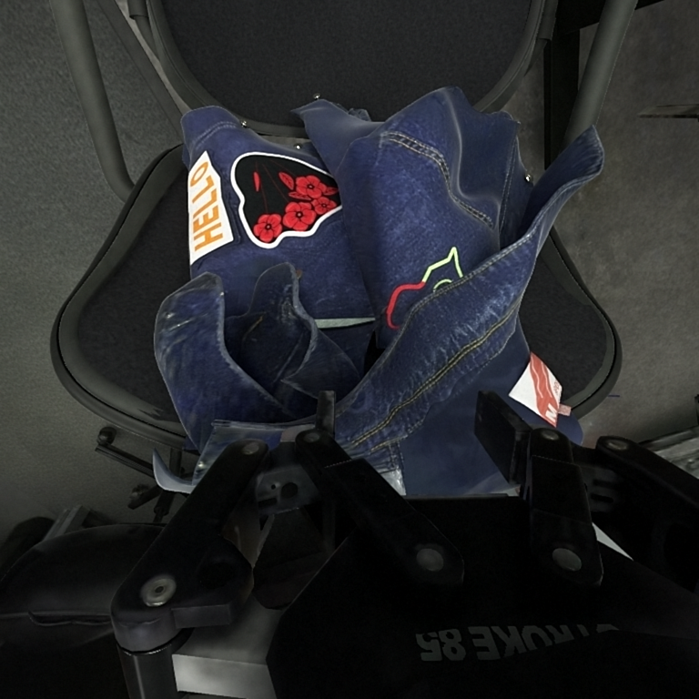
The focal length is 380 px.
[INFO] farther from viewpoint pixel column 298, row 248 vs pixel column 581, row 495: pixel column 298, row 248
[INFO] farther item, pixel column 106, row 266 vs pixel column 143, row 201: pixel column 143, row 201
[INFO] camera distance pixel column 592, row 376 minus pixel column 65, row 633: -558 mm
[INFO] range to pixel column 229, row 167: 355 mm
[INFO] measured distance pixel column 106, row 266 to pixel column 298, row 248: 175 mm
